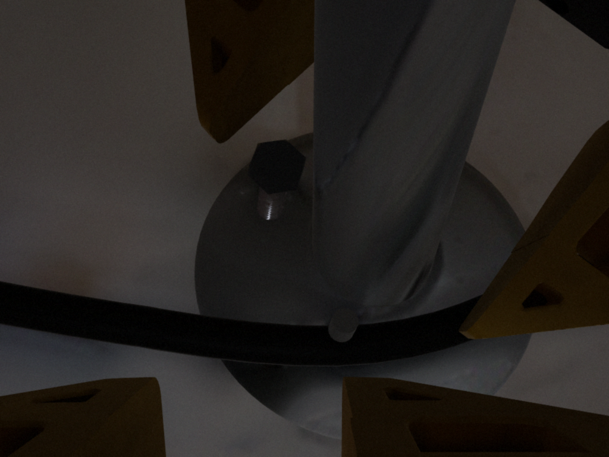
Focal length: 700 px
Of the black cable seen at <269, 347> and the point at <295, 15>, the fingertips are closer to the black cable seen at <269, 347>.
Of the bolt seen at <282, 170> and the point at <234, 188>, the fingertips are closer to the bolt seen at <282, 170>.
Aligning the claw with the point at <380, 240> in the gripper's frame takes 19 mm right and 3 mm up.
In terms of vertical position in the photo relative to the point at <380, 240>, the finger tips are further down.
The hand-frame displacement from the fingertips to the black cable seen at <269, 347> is 1 mm left, 20 mm down and 49 mm forward.
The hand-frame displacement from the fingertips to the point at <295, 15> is 4 mm right, 39 mm up and 66 mm forward.
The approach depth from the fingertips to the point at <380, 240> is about 45 mm.
